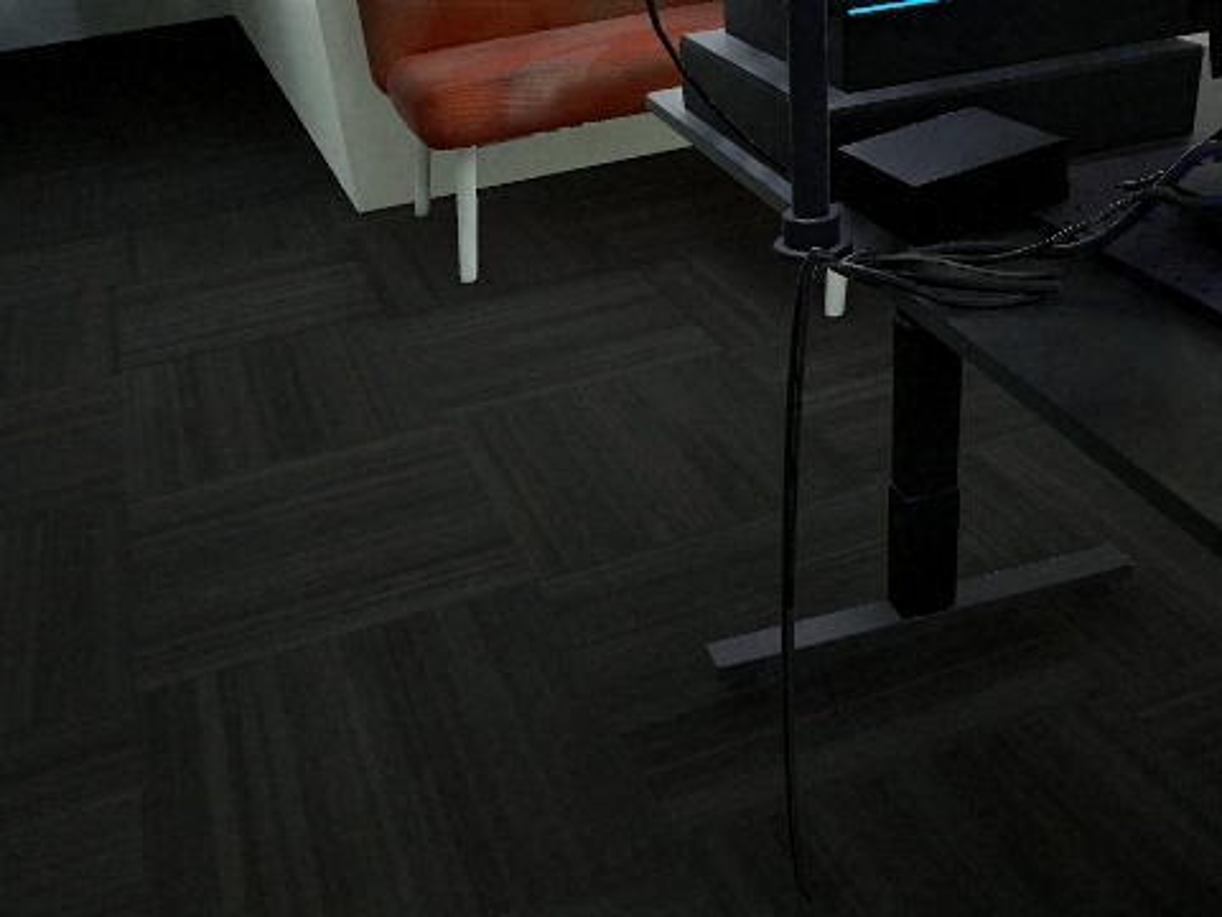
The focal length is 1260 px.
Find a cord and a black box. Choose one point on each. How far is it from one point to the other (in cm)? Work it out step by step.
Cord: pixel (983, 304), depth ≈ 82.6 cm
Black box: pixel (973, 174), depth ≈ 91.6 cm
Gap in the image plane ≈ 10.7 cm
Depth gap = 91.6 − 82.6 = 9.0 cm
Total distance = √(gap in the image plane² + depth gap²) = √(10.7² + 9.0²) = 14.0 cm
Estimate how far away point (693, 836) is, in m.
1.506
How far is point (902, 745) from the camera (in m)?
1.607
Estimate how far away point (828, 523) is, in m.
2.059
